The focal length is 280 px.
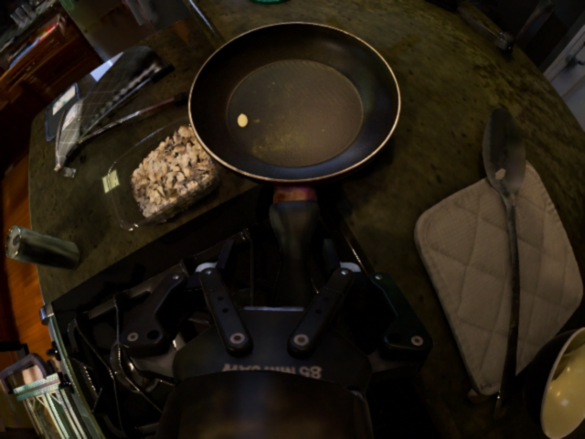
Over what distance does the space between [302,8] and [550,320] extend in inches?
20.24

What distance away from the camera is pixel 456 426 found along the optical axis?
186 millimetres

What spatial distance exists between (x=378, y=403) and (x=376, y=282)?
0.969ft

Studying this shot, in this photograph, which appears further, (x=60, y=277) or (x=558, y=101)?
(x=60, y=277)

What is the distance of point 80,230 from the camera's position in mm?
433

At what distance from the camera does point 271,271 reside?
15.72 inches

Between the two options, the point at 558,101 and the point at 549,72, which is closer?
the point at 558,101

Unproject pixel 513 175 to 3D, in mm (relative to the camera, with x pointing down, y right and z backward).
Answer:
(-50, 247, -240)

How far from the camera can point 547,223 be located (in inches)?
8.90

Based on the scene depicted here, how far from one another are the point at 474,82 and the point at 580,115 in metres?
1.501

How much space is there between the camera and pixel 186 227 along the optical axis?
42.1 cm

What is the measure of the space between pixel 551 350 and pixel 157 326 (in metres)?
0.308

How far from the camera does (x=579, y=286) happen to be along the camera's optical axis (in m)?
0.203

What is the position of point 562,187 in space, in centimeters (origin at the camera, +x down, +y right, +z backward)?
(-4.2, 35.8, -24.3)

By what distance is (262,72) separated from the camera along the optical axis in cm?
28.4

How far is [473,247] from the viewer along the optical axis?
8.87 inches

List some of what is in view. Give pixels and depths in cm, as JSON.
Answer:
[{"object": "stove grate", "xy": [190, 262], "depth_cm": 37.0}, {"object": "tall can", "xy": [21, 247], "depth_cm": 27.7}, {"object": "clear food container", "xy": [127, 220], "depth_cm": 37.6}, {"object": "quilted light mat", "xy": [473, 243], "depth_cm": 22.6}, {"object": "metal spoon", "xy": [505, 138], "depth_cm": 24.1}, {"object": "frying pan", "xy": [337, 82], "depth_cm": 27.7}]

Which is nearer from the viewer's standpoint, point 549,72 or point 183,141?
point 183,141
